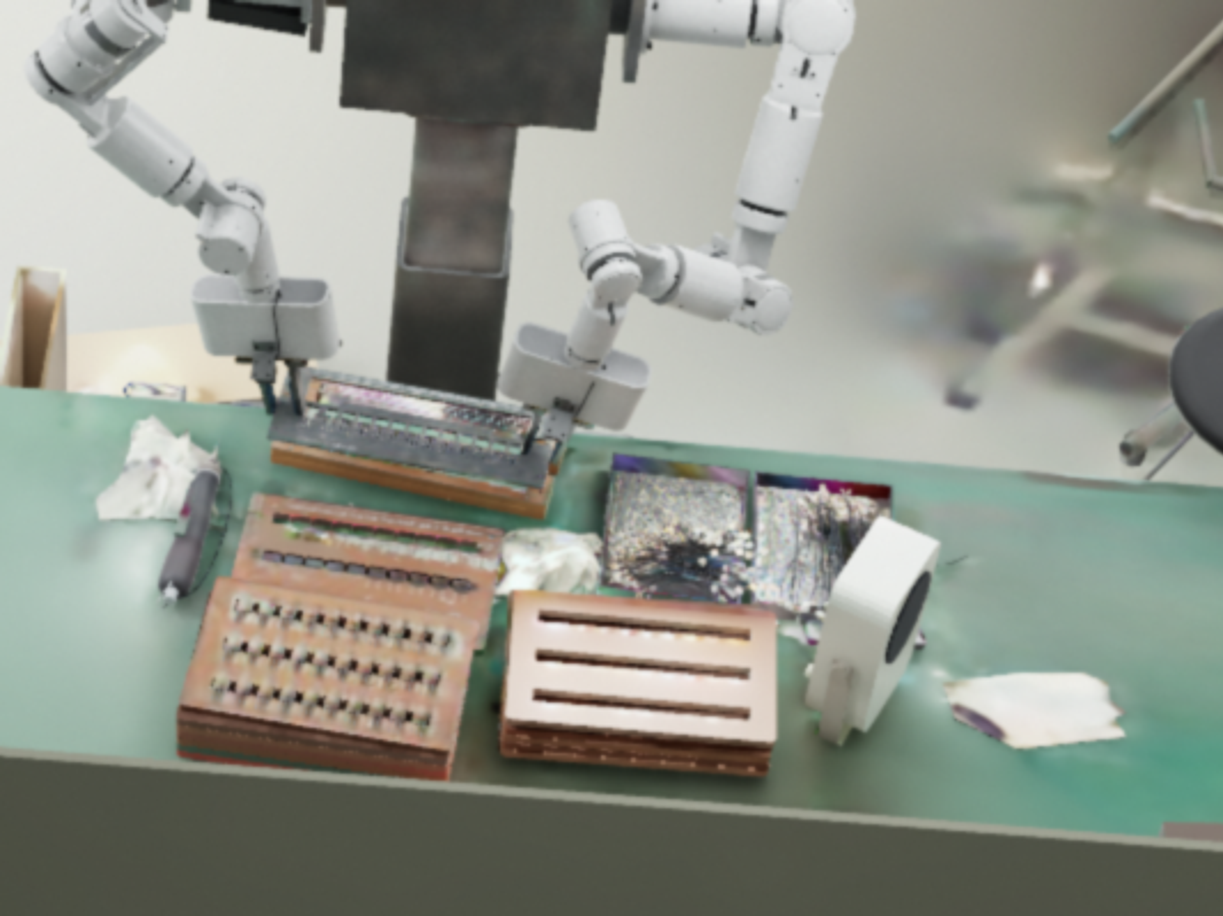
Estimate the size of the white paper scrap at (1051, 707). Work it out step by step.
Actual size ≈ 19.4 cm
Opposite edges: (954, 718), (1112, 701)
Apparent size = sqrt((1112 - 954)^2 + (718 - 701)^2) = 159 px
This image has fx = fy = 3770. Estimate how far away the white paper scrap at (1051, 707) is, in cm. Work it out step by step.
Depth = focal length * actual size / apparent size = 3770 * 19.4 / 159 = 460.0 cm
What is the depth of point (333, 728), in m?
4.126
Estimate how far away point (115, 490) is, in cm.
443.8
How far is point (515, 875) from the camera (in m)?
3.839
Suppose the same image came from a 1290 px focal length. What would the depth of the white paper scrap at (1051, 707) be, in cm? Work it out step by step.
Depth = focal length * actual size / apparent size = 1290 * 19.4 / 159 = 157.4 cm
